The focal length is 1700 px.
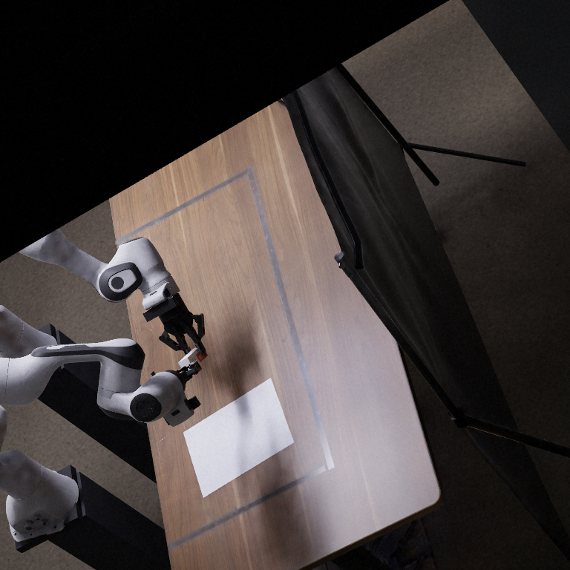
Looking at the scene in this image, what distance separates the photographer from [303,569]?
4037 millimetres

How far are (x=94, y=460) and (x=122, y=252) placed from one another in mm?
1631

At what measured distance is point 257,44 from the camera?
253.1cm

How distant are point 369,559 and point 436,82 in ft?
7.24

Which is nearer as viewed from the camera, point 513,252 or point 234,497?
point 234,497

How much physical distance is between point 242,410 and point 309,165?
3.412 feet

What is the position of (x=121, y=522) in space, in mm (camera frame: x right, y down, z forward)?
(-448, 649, 4638)

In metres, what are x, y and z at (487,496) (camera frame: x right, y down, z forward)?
(0.585, 0.613, 4.906)

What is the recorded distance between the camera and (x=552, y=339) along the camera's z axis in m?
5.06

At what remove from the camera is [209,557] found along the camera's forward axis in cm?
418.9

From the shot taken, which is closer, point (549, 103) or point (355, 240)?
point (549, 103)

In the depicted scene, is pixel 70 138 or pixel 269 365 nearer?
pixel 70 138

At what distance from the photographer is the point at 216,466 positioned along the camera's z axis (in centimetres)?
432.0

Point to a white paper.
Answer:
(215, 441)

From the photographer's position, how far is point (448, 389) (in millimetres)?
4017

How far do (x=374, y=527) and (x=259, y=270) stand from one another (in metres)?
0.90

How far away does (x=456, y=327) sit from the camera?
449.8 centimetres

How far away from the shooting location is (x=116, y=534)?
15.012 ft
